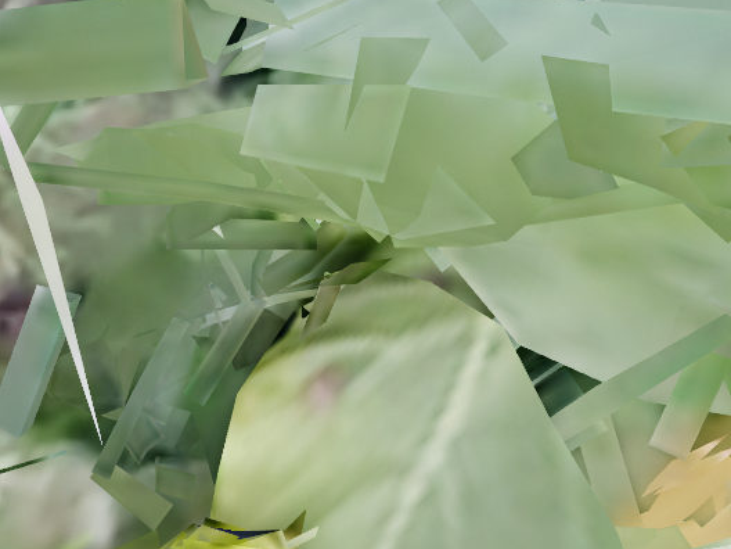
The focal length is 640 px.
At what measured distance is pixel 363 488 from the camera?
16.4 centimetres

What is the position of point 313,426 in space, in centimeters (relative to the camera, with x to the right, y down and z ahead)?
(-1.5, 4.3, 18.1)

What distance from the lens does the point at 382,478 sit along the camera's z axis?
162 mm

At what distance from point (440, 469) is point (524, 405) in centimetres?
2.5

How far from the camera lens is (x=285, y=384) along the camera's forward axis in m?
0.19

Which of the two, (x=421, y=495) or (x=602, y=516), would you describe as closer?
(x=602, y=516)

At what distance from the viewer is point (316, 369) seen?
0.19m

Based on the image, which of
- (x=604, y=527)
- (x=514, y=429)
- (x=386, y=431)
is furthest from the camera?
(x=386, y=431)

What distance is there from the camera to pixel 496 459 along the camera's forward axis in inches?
5.80

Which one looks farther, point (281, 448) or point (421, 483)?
point (281, 448)

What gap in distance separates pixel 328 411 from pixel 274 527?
3.4cm

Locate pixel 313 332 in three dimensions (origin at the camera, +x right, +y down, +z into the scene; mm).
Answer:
(-16, 18, 199)

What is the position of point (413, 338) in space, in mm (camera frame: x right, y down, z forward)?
(13, 18, 178)

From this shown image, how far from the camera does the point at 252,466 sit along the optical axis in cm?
18.5

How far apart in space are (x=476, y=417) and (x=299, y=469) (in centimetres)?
5.3

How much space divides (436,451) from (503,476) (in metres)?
0.02

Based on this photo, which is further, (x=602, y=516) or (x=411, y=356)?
(x=411, y=356)

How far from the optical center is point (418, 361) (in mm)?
174

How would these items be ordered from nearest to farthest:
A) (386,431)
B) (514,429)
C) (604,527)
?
(604,527) → (514,429) → (386,431)

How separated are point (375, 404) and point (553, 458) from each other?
0.05 metres

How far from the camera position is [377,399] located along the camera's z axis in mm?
175

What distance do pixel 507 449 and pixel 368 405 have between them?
4.2 centimetres

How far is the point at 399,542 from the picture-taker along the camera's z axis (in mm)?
150
